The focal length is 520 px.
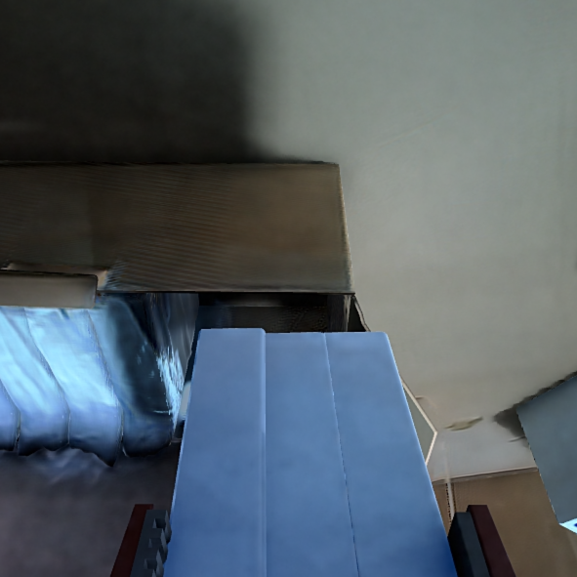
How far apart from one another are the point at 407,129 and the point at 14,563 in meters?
0.24

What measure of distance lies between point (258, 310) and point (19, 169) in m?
0.14

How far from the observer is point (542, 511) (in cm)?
40.9

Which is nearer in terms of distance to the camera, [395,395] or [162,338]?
[395,395]

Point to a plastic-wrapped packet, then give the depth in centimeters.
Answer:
[136,348], 20.5 centimeters

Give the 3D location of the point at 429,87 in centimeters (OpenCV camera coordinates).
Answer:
(6.1, -8.7, 22.8)

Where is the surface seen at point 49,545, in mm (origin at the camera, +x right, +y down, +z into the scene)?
(-94, 101, 207)

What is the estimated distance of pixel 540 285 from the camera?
11.85 inches

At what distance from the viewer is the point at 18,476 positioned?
8.98 inches

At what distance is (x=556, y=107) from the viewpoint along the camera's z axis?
0.23m

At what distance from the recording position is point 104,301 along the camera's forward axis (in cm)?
18.8

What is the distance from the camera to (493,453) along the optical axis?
41.8cm

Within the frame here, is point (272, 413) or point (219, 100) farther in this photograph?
point (219, 100)

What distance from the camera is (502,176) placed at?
10.05 inches

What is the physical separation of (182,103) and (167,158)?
29 mm

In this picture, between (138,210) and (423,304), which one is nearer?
(138,210)

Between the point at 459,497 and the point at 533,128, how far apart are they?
12.52 inches

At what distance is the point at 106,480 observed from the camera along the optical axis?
8.93 inches
